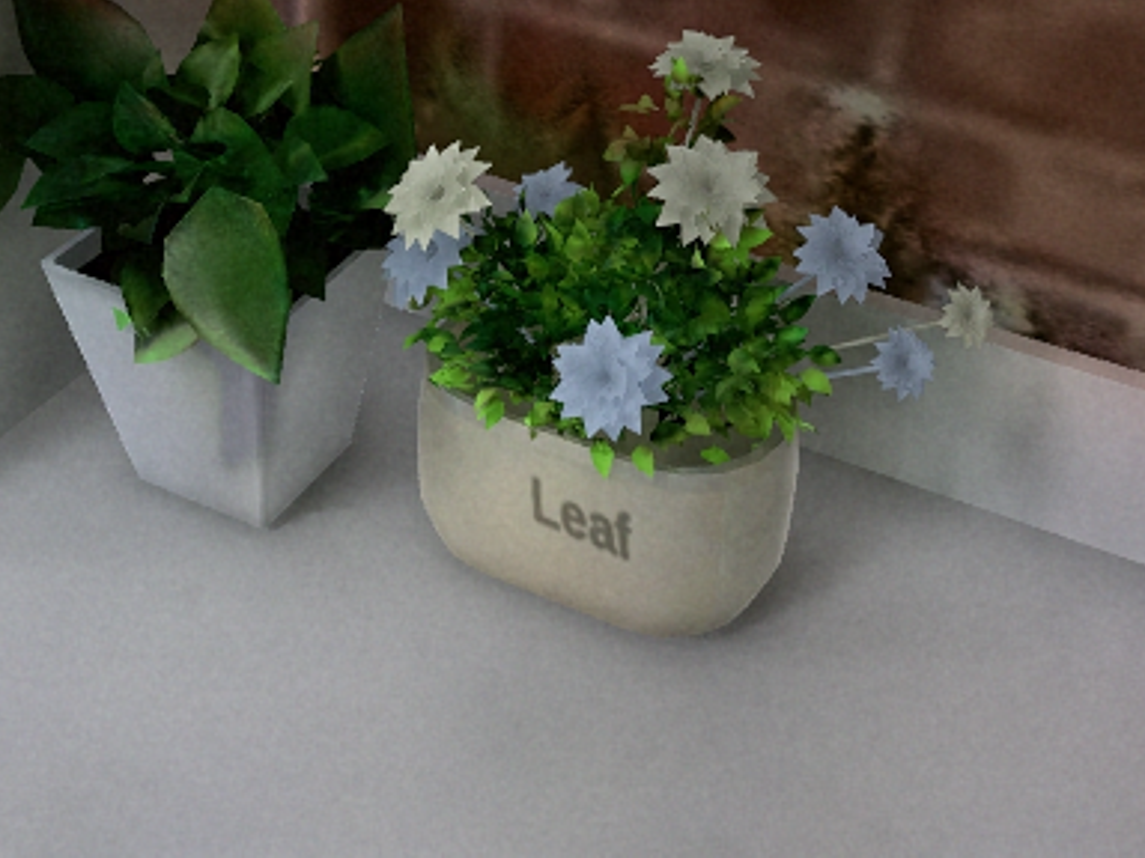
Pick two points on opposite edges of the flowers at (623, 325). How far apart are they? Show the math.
True size ~ 17.0 cm
Opposite edges: (450, 146), (793, 501)
Apparent size = sqrt((793 - 450)**2 + (501 - 146)**2) = 494 px
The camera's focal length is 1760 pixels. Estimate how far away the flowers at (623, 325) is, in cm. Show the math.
Depth = focal length * true size / apparent size = 1760 * 17.0 / 494 = 60.6 cm
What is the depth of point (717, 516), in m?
0.591
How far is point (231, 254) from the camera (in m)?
0.543
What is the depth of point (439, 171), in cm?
59.1
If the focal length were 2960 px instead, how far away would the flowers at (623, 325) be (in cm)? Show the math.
Depth = focal length * true size / apparent size = 2960 * 17.0 / 494 = 101.9 cm
